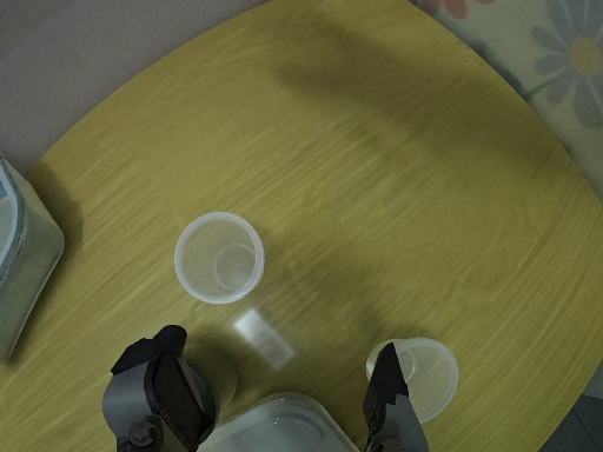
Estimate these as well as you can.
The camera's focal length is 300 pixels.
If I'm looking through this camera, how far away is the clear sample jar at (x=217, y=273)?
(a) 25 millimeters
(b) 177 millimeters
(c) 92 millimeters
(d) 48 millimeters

b

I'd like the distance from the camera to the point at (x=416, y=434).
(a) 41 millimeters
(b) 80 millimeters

b

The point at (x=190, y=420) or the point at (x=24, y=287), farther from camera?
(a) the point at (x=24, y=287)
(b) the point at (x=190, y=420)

a

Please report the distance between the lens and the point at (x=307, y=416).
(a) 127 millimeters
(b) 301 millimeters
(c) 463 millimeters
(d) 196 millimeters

d

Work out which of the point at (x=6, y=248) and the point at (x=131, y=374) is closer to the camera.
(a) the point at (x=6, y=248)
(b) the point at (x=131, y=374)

b

